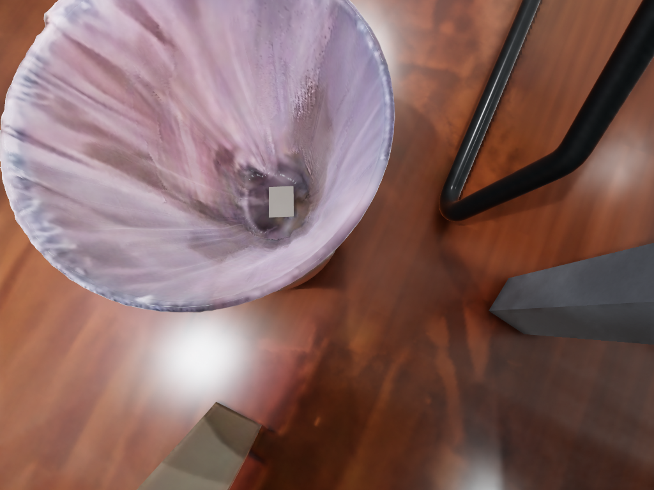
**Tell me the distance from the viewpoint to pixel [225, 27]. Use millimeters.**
322

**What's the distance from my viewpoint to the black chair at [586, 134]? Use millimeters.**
303

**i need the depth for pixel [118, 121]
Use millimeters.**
333

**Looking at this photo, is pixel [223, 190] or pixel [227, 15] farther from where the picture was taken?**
pixel [223, 190]

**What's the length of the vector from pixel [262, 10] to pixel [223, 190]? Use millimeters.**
227

